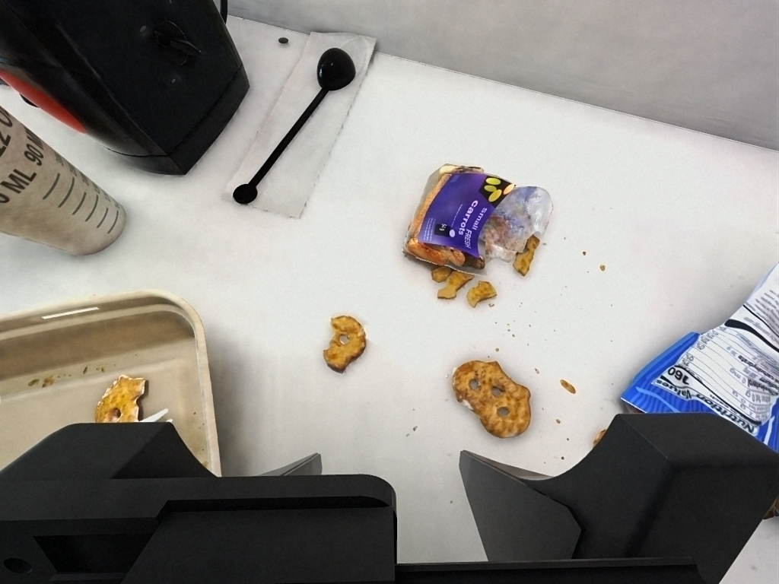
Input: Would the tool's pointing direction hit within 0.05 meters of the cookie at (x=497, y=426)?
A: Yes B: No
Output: B
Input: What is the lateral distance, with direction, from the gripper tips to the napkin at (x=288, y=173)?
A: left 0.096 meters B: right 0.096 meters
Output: A
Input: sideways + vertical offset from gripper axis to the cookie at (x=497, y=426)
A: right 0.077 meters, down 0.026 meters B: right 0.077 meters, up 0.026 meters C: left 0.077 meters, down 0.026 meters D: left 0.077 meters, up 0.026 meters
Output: A
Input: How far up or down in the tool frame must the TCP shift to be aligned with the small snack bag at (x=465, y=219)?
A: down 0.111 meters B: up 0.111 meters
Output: B
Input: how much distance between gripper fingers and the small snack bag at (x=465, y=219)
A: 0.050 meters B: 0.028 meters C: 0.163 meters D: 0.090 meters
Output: C
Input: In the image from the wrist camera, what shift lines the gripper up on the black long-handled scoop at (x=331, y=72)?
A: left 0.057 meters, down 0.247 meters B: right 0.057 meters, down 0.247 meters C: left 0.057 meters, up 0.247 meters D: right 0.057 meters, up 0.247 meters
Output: C
